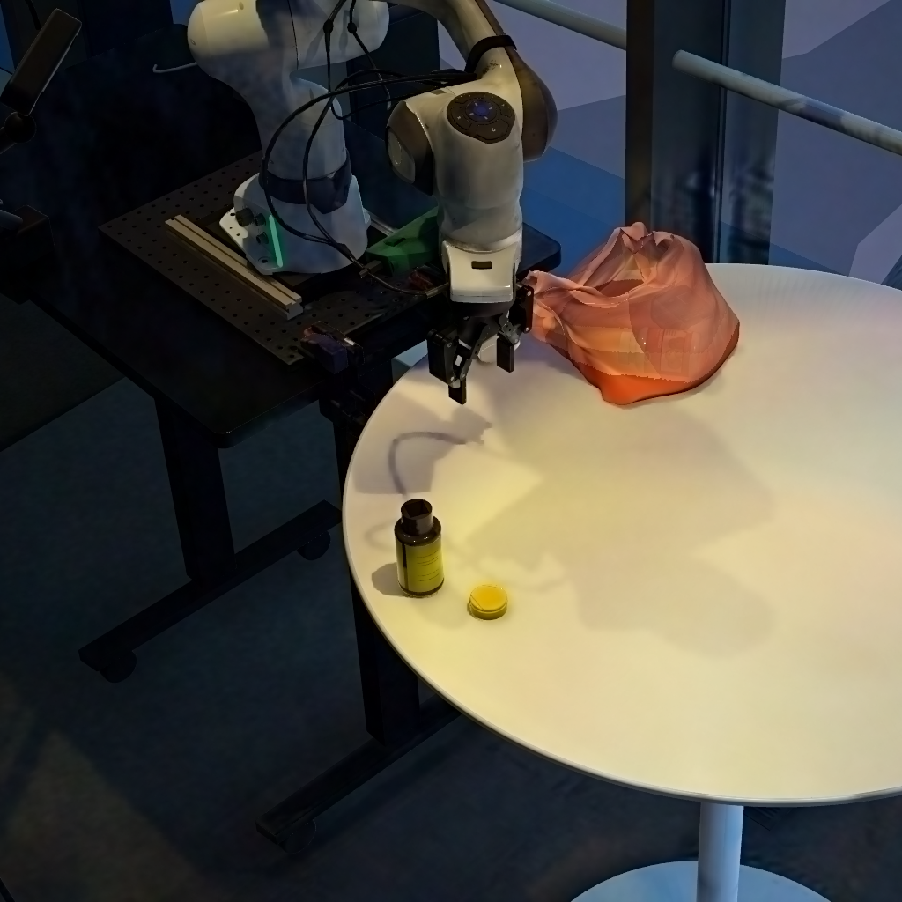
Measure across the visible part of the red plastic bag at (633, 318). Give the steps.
True size ≈ 20.5 cm
Opposite edges: (561, 354), (712, 280)
Apparent size = √((712 − 561)² + (354 − 280)²) = 168 px
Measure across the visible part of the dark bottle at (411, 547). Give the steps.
True size ≈ 4.9 cm
Opposite edges: (395, 548), (442, 546)
Apparent size = √((442 − 395)² + (548 − 546)²) = 47 px
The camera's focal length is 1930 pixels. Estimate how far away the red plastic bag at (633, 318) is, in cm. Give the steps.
Distance = focal length × true size ÷ apparent size = 1930 × 20.5 ÷ 168 = 235.5 cm
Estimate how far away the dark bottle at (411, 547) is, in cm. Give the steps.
Distance = focal length × true size ÷ apparent size = 1930 × 4.9 ÷ 47 = 201.2 cm
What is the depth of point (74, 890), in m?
3.112
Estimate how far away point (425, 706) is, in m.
3.252
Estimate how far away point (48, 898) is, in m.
3.101
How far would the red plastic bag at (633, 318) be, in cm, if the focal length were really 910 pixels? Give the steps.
Distance = focal length × true size ÷ apparent size = 910 × 20.5 ÷ 168 = 111.0 cm
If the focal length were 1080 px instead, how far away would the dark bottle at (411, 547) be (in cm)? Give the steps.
Distance = focal length × true size ÷ apparent size = 1080 × 4.9 ÷ 47 = 112.6 cm
